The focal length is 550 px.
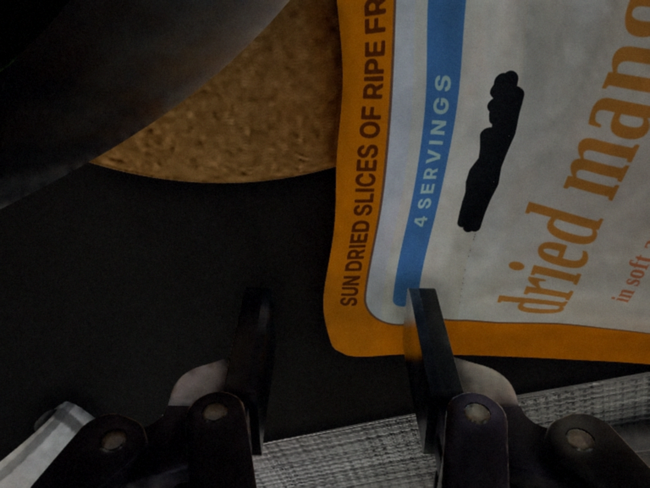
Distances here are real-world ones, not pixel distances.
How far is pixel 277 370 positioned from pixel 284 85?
0.340 feet

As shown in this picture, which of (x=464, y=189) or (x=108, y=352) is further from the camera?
(x=108, y=352)

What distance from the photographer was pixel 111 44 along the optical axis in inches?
0.77

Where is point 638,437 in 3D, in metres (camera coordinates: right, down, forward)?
(0.112, 0.069, 0.198)

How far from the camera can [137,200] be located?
0.503 ft

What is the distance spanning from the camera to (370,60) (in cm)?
11.3

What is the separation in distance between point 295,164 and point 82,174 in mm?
59

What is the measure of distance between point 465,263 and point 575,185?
0.121 ft

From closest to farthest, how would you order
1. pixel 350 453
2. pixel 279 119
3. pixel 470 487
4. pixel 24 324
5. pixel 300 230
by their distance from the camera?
pixel 470 487, pixel 279 119, pixel 300 230, pixel 24 324, pixel 350 453

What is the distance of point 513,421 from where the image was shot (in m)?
0.115

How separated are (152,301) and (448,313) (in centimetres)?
9.2

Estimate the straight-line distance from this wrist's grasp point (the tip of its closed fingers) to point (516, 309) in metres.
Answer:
0.053

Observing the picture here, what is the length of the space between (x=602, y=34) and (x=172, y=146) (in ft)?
0.319

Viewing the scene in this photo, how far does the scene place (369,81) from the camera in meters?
0.116

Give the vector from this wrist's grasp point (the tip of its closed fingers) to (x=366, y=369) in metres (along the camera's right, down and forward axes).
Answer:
(0.010, 0.024, 0.036)

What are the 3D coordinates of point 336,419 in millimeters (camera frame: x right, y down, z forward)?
(4, 65, 206)

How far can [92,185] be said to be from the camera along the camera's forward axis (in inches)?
5.93

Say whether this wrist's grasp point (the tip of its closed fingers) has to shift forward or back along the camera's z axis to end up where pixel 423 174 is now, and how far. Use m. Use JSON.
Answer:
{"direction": "back", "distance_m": 0.019}

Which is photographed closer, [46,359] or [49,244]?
[49,244]

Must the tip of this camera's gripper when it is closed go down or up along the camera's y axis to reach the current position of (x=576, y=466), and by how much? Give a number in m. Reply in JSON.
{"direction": "down", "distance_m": 0.021}

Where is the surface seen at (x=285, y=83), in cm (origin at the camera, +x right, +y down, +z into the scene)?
(-0.9, -3.6, 12.5)

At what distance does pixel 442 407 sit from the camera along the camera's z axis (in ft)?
0.389

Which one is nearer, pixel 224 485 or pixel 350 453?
pixel 224 485

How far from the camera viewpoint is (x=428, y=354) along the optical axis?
0.127 meters

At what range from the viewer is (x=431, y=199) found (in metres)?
0.142

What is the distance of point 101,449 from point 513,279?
0.357 ft

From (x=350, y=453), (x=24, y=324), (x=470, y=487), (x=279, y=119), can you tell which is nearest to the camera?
(x=470, y=487)
